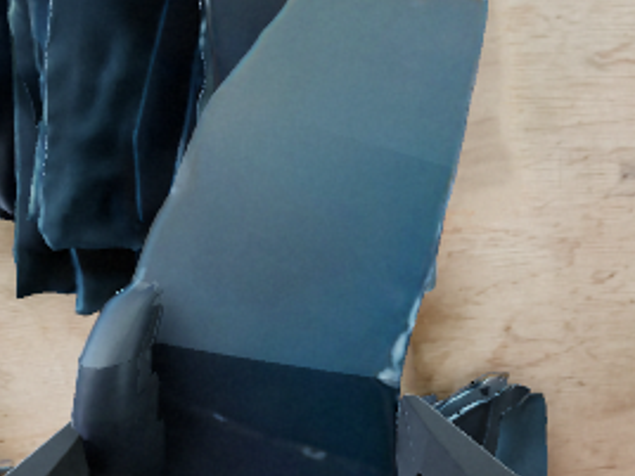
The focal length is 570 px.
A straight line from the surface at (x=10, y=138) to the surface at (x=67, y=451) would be 144 millimetres long.
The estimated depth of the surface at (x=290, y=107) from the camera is 125 millimetres.
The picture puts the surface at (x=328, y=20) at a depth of 136 millimetres.
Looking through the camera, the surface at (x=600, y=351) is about 282 millimetres away.
